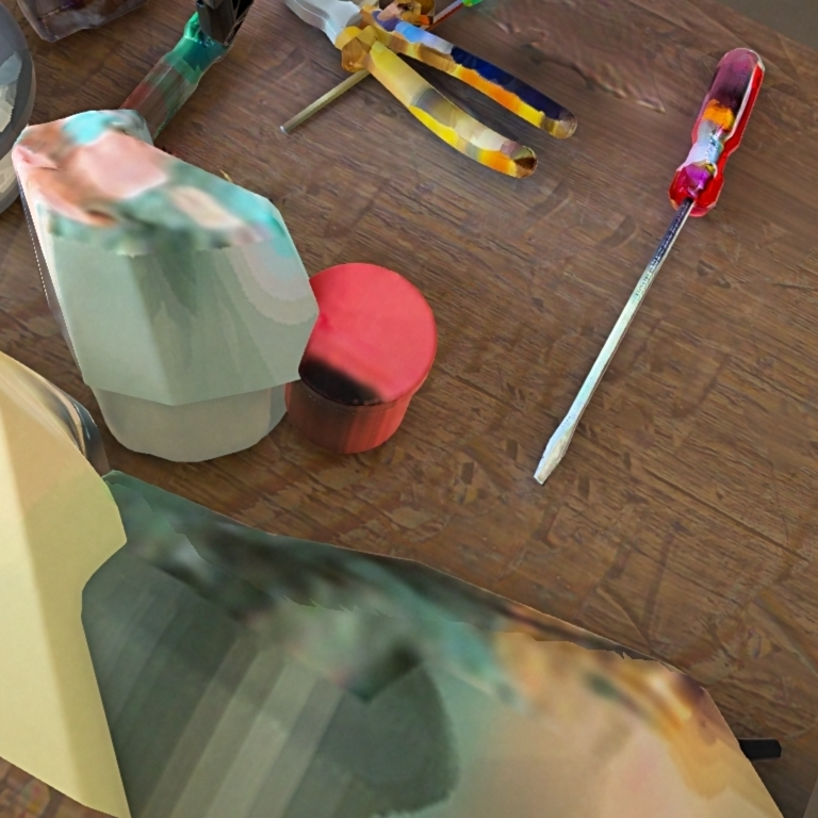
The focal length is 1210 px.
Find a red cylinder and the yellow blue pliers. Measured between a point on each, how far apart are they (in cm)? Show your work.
Red cylinder: pixel (346, 371), depth ≈ 50.9 cm
Yellow blue pliers: pixel (370, 22), depth ≈ 64.1 cm
Difference in the image plane ≈ 18.9 cm
Depth difference = 64.1 - 50.9 = 13.2 cm
Straight-line distance = √(difference in the image plane² + depth difference²) = √(18.9² + 13.2²) = 23.1 cm
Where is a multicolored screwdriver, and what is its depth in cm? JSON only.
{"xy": [709, 159], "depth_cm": 63.2}
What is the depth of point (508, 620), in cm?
50.3
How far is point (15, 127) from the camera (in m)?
0.542
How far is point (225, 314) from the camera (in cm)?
48.9
